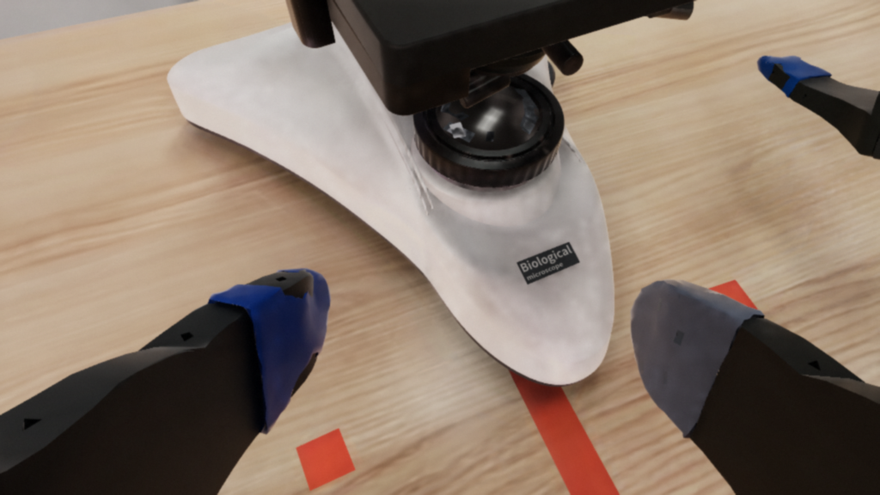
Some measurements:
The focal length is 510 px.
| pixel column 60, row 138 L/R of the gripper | left |
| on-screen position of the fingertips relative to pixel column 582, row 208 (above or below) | below |
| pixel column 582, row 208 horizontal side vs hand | right |
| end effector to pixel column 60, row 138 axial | 0.21 m |
